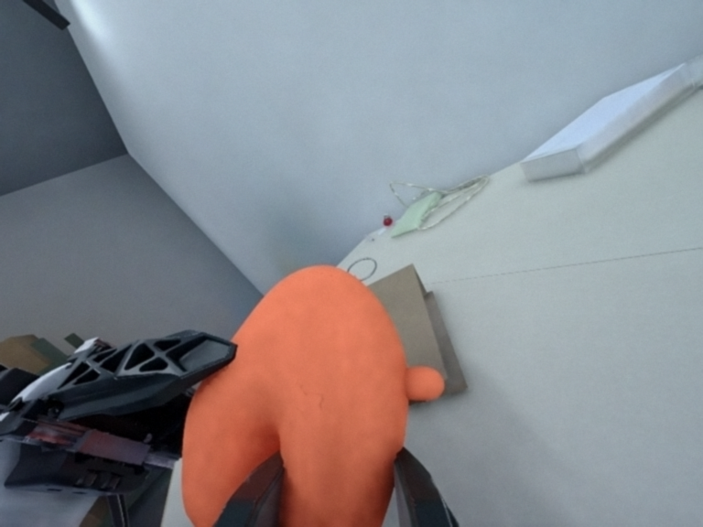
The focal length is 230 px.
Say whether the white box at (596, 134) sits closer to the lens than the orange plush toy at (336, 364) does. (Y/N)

N

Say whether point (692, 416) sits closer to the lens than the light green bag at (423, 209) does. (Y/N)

Y

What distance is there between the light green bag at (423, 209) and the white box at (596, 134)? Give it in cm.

about 34 centimeters

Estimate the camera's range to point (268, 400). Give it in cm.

about 8 centimeters

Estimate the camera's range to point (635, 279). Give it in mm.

about 155 millimeters

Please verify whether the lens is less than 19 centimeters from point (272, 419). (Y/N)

Y

